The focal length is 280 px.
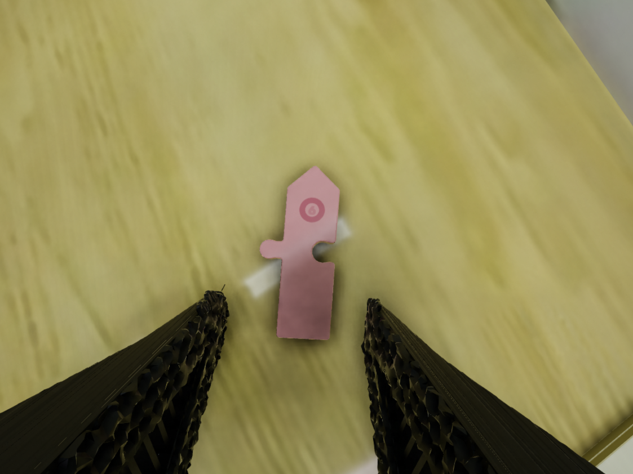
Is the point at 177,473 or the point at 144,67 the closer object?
the point at 177,473

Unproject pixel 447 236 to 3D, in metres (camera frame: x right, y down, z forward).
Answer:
(0.054, 0.000, 0.122)

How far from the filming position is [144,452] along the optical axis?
0.06 metres

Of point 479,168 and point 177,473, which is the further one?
point 479,168

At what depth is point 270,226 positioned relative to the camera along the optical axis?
120mm

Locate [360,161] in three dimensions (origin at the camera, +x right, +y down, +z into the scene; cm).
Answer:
(1.9, -3.3, 12.5)

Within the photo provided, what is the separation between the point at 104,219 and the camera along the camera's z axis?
0.12 metres

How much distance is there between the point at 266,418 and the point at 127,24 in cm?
18.9

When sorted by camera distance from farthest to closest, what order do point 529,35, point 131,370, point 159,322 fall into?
point 529,35
point 159,322
point 131,370

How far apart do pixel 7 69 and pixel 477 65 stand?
0.723ft

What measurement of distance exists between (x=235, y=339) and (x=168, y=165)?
0.266 ft

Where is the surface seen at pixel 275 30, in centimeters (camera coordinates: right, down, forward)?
(-2.0, -9.8, 13.2)

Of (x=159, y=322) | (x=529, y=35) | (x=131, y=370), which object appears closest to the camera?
(x=131, y=370)

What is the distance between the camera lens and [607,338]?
0.390ft

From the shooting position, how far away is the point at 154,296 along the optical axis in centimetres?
11.5

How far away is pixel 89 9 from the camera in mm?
131

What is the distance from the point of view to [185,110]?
0.13 meters

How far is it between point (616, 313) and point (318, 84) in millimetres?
156

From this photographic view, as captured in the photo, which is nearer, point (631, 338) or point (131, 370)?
point (131, 370)

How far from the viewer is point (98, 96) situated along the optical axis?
125mm

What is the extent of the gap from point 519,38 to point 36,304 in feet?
0.80

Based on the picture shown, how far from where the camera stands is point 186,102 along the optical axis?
126 millimetres
